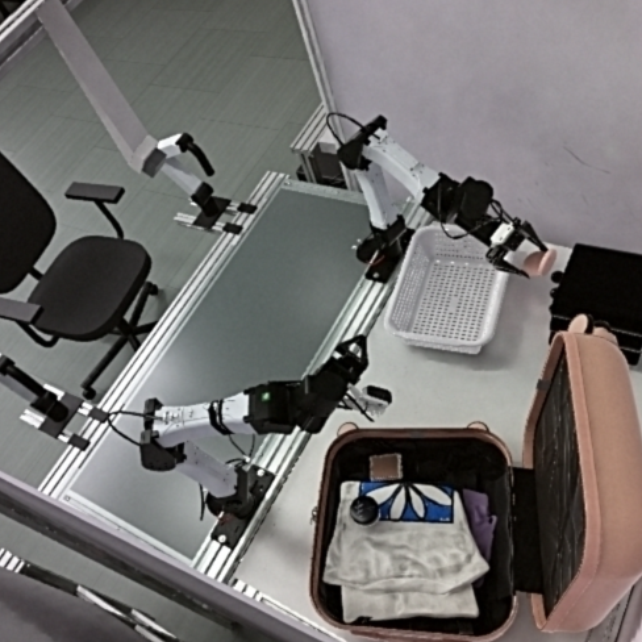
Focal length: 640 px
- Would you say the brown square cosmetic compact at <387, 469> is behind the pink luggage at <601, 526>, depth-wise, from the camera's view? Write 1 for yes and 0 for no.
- 1
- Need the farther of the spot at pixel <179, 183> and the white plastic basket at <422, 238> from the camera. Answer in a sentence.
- Looking at the spot at pixel <179, 183> and the white plastic basket at <422, 238>, the one further back is the spot at pixel <179, 183>.
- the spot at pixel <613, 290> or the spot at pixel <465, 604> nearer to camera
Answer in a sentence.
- Of the spot at pixel <613, 290> and the spot at pixel <465, 604>, the camera is closer to the spot at pixel <465, 604>.
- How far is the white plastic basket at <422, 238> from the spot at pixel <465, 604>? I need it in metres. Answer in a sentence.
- A string stretched from the white plastic basket at <422, 238> to the spot at pixel <465, 604> would measure 0.93 m.
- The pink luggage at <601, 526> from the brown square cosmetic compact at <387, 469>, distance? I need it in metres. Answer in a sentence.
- The Euclidean distance from the pink luggage at <601, 526> to the brown square cosmetic compact at <387, 469> measures 0.63 m.
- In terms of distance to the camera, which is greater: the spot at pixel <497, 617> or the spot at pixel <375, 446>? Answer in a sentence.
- Of the spot at pixel <497, 617> and the spot at pixel <375, 446>, the more distant from the viewpoint is the spot at pixel <375, 446>.
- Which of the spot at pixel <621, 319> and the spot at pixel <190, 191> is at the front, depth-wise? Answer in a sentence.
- Of the spot at pixel <621, 319> and the spot at pixel <190, 191>, nearest the camera position is the spot at pixel <621, 319>.
